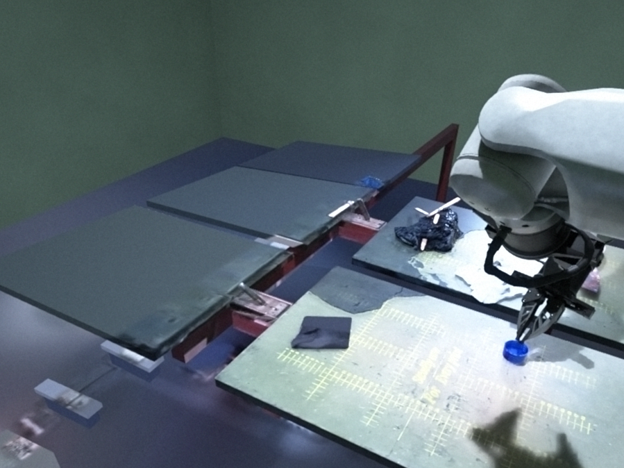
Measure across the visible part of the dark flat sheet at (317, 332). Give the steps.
Actual size ≈ 9.4 cm
Opposite edges: (298, 332), (350, 332)
Size in the image = 350 - 298 = 52 px
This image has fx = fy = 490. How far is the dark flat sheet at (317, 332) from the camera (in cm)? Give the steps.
Distance = focal length × actual size / size in the image = 490 × 9.4 / 52 = 88.6 cm
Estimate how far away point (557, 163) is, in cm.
34.8
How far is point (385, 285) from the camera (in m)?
1.025
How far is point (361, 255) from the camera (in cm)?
111.9
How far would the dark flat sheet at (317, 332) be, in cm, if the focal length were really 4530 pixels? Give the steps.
Distance = focal length × actual size / size in the image = 4530 × 9.4 / 52 = 818.9 cm
